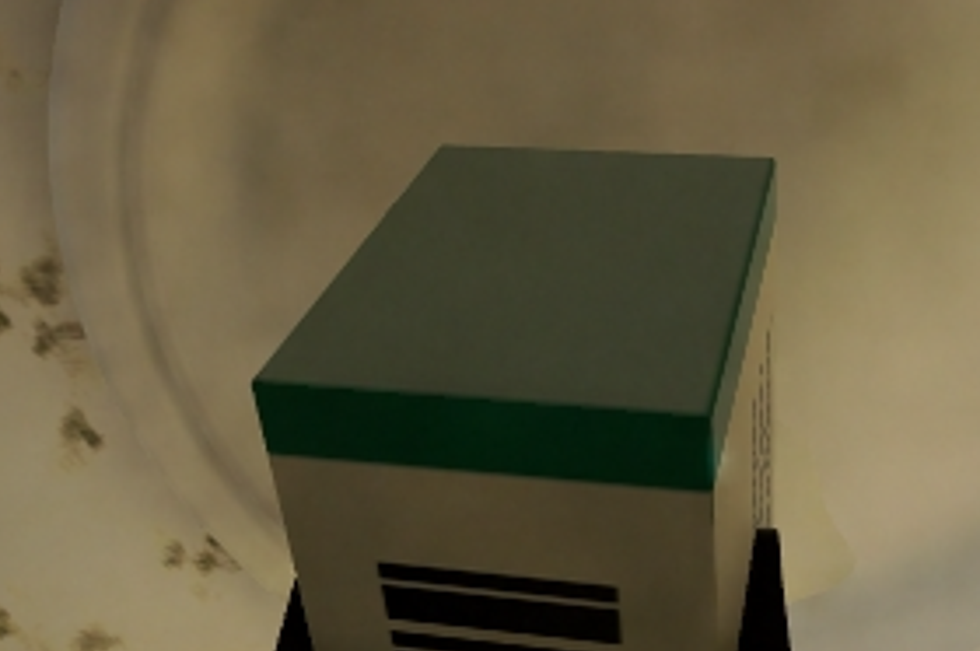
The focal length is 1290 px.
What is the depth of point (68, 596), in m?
0.32
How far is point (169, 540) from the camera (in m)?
0.31
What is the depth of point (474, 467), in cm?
8.7
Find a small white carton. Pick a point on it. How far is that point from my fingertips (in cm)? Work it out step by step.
Where the fingertips would meet: at (551, 591), depth ≈ 12.3 cm
Small white carton: at (449, 390), depth ≈ 8.5 cm
Forward = object depth - fingertip depth = 8.5 - 12.3 = -3.8 cm
Right of the fingertips ≈ -0.4 cm
Down from the fingertips ≈ -2.2 cm
Straight-line distance = √(forward² + right² + down²) = √((-3.8)² + (-0.4)² + (-2.2)²) = 4.4 cm
